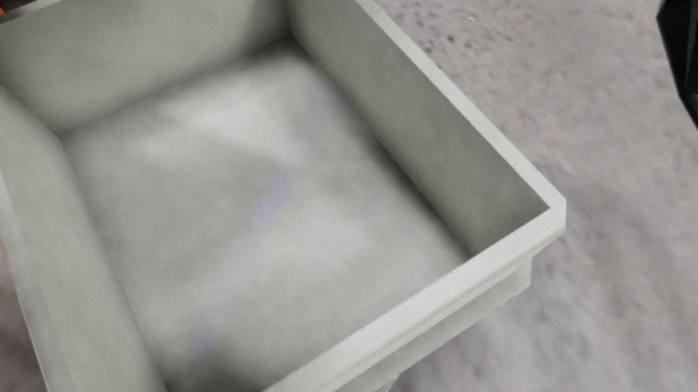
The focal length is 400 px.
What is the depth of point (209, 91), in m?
0.084
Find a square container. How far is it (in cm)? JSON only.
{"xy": [138, 176], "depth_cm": 7.6}
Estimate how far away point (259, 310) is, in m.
0.066
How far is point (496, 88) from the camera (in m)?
0.120
